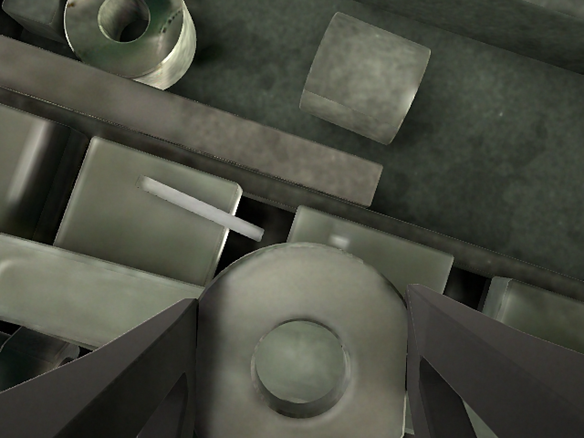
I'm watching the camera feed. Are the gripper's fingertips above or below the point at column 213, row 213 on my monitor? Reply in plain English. The gripper's fingertips appear below the point at column 213, row 213 in the image.
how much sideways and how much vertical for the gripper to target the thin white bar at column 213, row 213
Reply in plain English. For a straight-on approach to the thin white bar at column 213, row 213, shift the end effector 23 mm to the left and 2 mm up.
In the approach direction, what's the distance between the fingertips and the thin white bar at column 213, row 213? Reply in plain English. For the fingertips to be even with the thin white bar at column 213, row 213, the arm must advance 46 mm.
